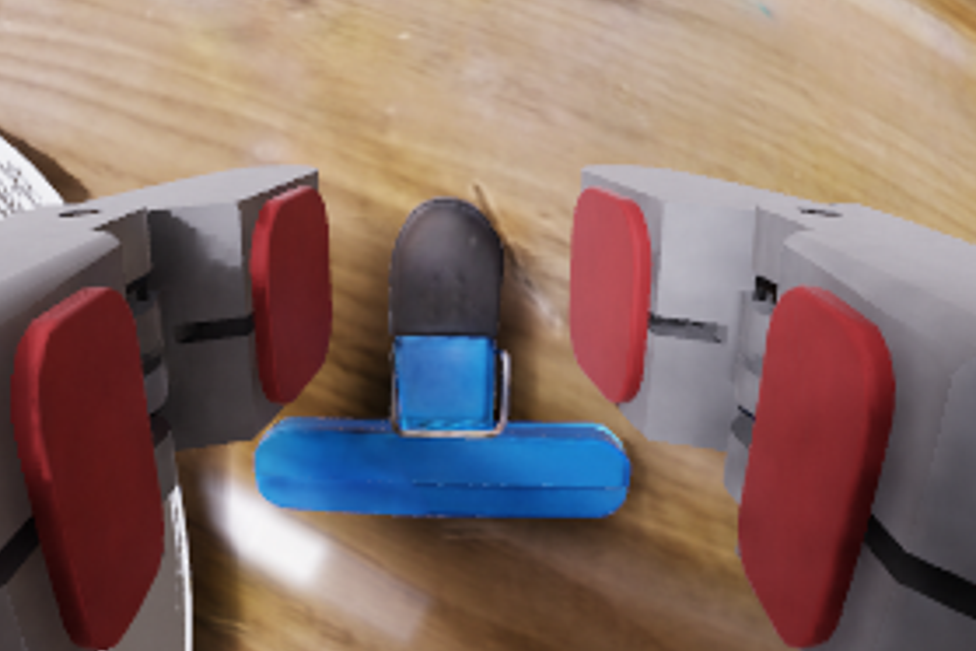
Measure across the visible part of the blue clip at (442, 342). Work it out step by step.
True size ~ 6.6 cm
Edge pixels: (442, 196), (442, 518)
Size in the image = 518 - 196 = 322 px
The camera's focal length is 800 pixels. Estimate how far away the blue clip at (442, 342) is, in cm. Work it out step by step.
Depth = focal length * true size / size in the image = 800 * 6.6 / 322 = 16.4 cm
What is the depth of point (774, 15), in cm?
18.8
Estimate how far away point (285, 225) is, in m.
0.112
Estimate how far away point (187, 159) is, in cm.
18.6
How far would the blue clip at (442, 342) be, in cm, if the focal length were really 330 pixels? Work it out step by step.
Depth = focal length * true size / size in the image = 330 * 6.6 / 322 = 6.8 cm
